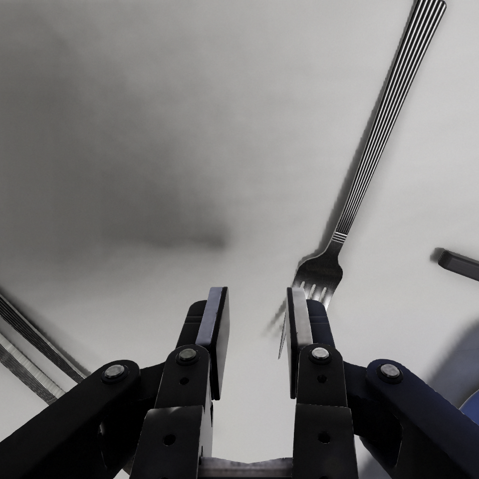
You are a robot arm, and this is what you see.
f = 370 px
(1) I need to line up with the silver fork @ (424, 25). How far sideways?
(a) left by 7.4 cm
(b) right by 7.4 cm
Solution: b
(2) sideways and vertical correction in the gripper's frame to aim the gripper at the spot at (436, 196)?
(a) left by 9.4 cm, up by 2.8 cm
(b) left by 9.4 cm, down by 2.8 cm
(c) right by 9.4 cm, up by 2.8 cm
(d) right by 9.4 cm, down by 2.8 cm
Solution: c
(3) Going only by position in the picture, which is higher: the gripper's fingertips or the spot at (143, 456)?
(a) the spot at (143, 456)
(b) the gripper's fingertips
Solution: b
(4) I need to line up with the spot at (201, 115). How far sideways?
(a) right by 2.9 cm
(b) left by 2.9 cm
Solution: b
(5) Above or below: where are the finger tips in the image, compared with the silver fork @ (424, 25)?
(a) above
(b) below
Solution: b
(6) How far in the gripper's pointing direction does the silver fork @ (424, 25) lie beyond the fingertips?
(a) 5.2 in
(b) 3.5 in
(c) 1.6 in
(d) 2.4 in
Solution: d
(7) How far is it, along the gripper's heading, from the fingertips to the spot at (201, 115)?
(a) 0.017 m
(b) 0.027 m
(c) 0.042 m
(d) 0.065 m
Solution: d
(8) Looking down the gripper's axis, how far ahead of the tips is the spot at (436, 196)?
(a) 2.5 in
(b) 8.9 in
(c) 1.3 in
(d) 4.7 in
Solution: a
